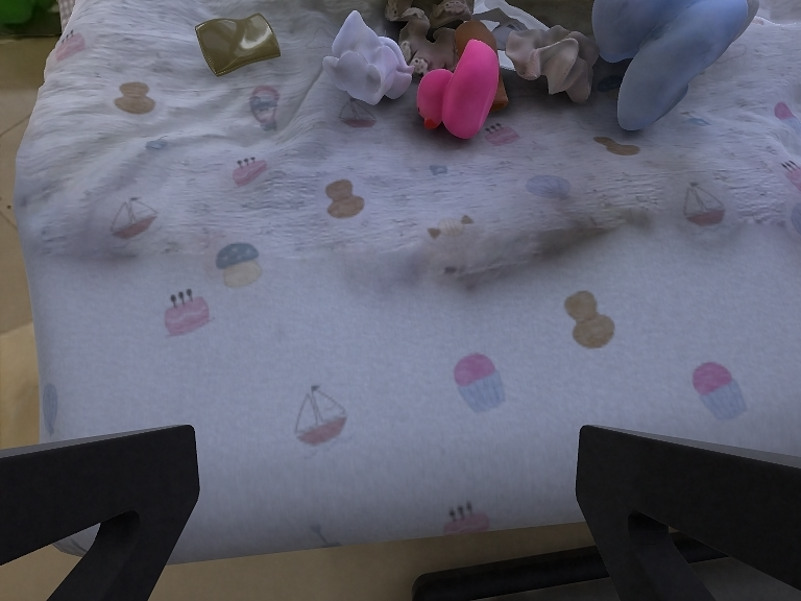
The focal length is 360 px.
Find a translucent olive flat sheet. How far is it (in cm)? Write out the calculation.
Position in the image: (249, 44)
Edges: (202, 52), (272, 29)
Apparent size = sqrt((272 - 202)^2 + (52 - 29)^2) = 74 px
True size: about 4.9 cm
Distance = focal length * true size / apparent size = 360 * 4.9 / 74 = 23.8 cm
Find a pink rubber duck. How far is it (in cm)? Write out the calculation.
Position in the image: (466, 102)
Edges: (423, 76), (494, 96)
Apparent size = sqrt((494 - 423)^2 + (96 - 76)^2) = 74 px
True size: about 4.4 cm
Distance = focal length * true size / apparent size = 360 * 4.4 / 74 = 21.4 cm
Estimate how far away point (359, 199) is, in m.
0.199
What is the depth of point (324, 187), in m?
0.203
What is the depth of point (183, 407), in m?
0.165
